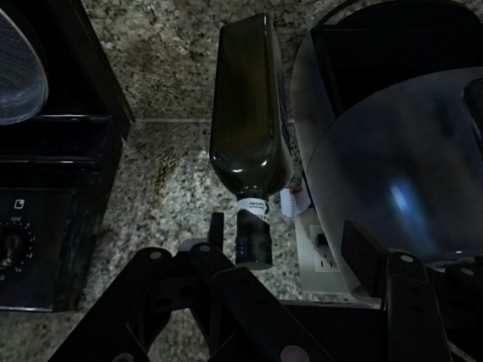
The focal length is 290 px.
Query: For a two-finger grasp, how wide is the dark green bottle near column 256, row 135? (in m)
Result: 0.087
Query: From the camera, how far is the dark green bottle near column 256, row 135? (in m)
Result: 0.265
